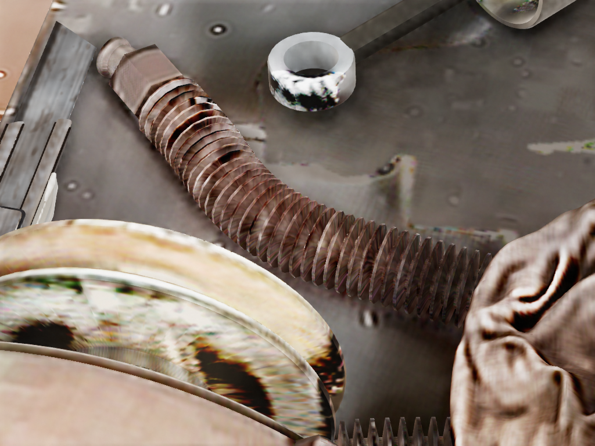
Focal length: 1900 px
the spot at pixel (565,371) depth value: 0.496 m
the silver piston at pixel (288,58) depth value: 0.656 m
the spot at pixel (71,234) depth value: 0.455 m
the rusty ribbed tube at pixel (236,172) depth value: 0.614 m
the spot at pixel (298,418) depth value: 0.473 m
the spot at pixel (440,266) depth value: 0.588 m
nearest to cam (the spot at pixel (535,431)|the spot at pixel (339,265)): The spot at pixel (535,431)
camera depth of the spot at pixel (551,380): 0.498 m
